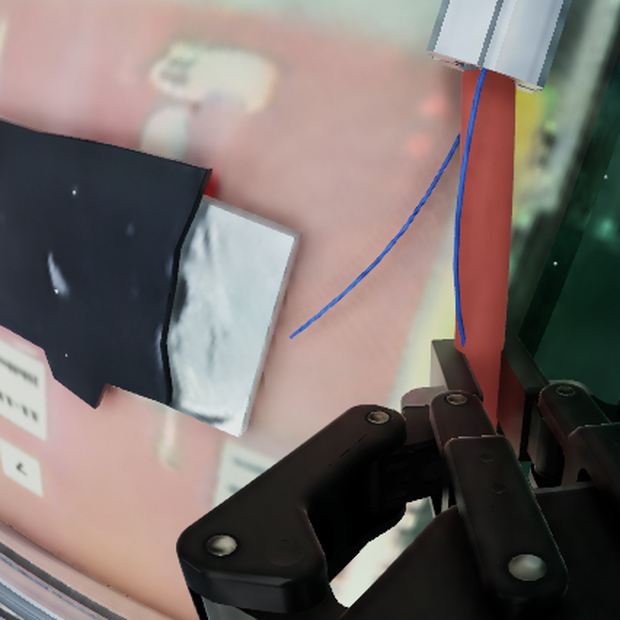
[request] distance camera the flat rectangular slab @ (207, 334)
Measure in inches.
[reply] It's 7.8 inches away.
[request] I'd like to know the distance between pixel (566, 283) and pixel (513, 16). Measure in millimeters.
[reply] roughly 91 millimeters
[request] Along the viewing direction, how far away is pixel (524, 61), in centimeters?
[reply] About 11.4 centimeters from the camera.
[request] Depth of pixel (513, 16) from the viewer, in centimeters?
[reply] Approximately 11.1 centimeters.
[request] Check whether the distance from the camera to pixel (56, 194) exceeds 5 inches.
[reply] yes
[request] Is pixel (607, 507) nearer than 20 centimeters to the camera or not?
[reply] yes
